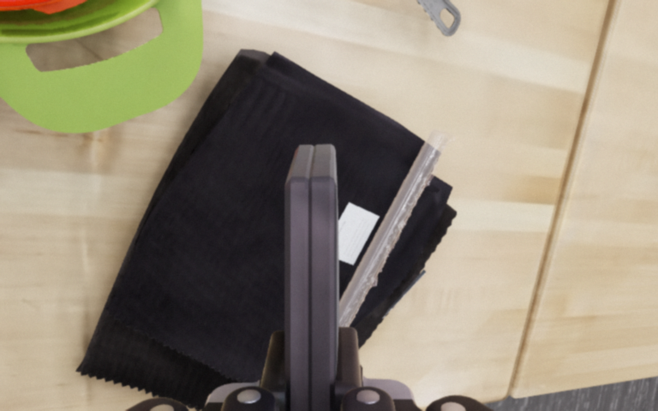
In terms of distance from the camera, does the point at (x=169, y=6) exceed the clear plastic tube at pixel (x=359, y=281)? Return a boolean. False
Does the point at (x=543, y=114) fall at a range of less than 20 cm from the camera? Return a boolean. False
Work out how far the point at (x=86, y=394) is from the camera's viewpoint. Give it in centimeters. Roughly 35.0 cm
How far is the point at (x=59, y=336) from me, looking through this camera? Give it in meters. Roughly 0.332 m
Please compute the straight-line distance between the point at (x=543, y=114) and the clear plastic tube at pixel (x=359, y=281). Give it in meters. Roughly 0.238 m
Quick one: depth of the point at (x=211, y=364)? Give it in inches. Roughly 14.0 in
